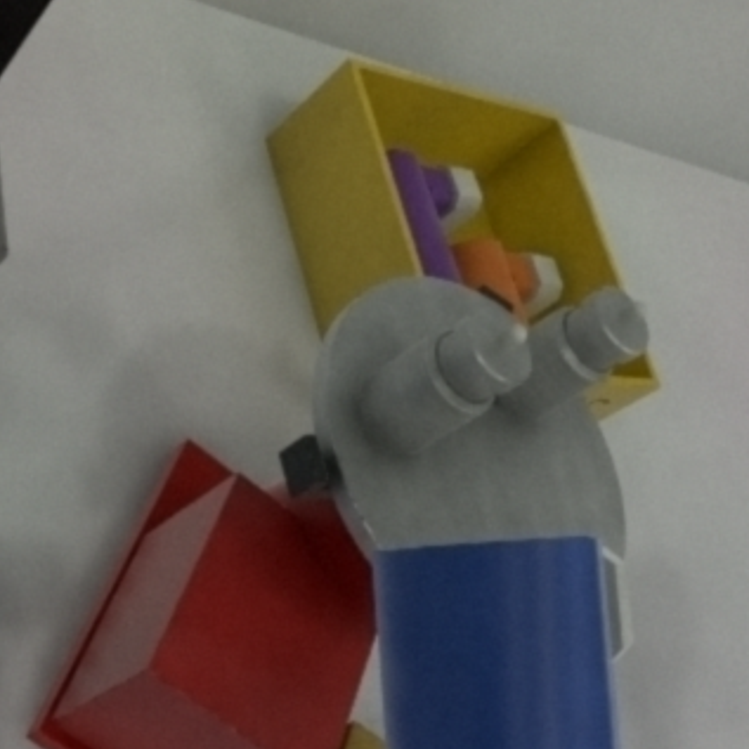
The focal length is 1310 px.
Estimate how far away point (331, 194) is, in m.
0.481
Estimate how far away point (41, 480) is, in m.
0.385
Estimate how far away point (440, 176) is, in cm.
52.1
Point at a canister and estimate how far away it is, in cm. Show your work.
Pixel: (424, 409)
Endpoints: (422, 340), (471, 420)
Apparent span = √((471 − 422)² + (420 − 340)²) = 94 px
Physical span ≈ 2.2 cm
Depth = focal length × physical span / apparent span = 1310 × 2.2 / 94 = 30.7 cm
